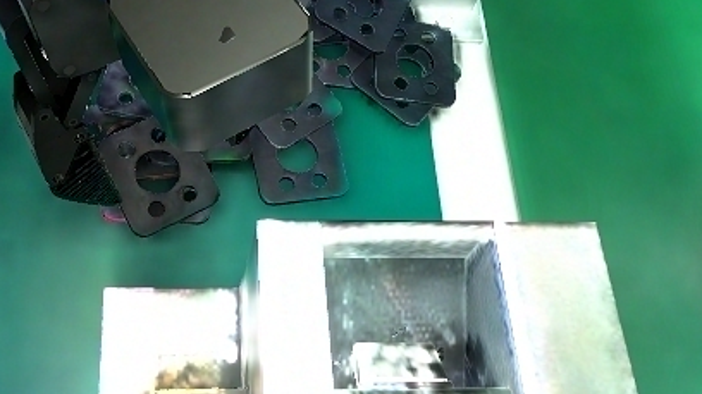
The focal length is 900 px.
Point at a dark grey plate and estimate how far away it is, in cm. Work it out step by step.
Location: (124, 167)
Endpoints: (134, 125), (180, 220)
Span in pixels = √((180 - 134)² + (220 - 125)²) = 106 px
Actual span ≈ 5.8 cm
Depth = focal length × actual span / span in pixels = 900 × 5.8 / 106 = 49.2 cm
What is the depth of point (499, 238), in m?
0.340
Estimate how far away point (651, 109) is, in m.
0.582
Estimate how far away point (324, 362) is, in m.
0.306
